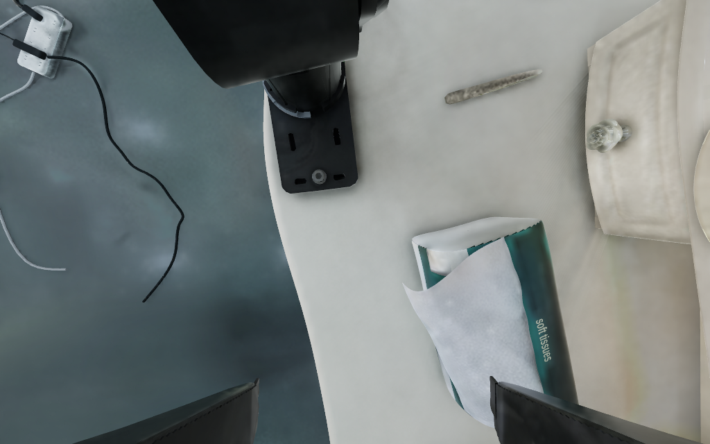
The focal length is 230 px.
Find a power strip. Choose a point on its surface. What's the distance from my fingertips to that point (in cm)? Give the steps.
Where the fingertips would meet: at (373, 404), depth ≈ 6.8 cm
Power strip: at (45, 43), depth ≈ 86.2 cm
Forward = object depth - fingertip depth = 86.2 - 6.8 = 79.4 cm
Right of the fingertips ≈ -116.7 cm
Down from the fingertips ≈ -72.4 cm
Straight-line distance = √(forward² + right² + down²) = √(79.4² + (-116.7)² + (-72.4)²) = 158.6 cm
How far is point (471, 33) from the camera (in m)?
0.216
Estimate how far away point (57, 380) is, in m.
0.998
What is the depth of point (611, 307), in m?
0.244
